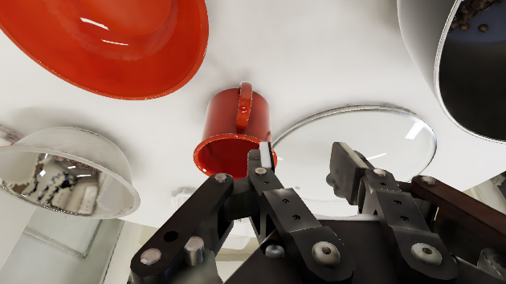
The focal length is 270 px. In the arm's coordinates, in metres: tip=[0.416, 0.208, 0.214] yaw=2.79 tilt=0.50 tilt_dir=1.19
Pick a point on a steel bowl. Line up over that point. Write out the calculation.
Steel bowl: at (32, 176)
Going straight down, the gripper lands at: (285, 35)
Gap right in the image ~ -0.363 m
Gap up in the image ~ -0.212 m
Image right, in the arm's axes = (cos(yaw), sin(yaw)) = (cos(2.79), sin(2.79)) = (-0.939, 0.344)
Image up, in the arm's axes = (-sin(yaw), cos(yaw)) = (-0.344, -0.939)
Move = gap right * image right + gap up * image up = -0.363 * (-0.939, 0.344) + (-0.212) * (-0.344, -0.939) = (0.414, 0.074) m
New position = tip + move = (0.416, 0.208) + (0.414, 0.074) = (0.830, 0.282) m
Distance to move = sqrt(0.414**2 + 0.074**2) = 0.421 m
Lined up before moving (within 0.02 m)? 0.421 >= 0.02, so no
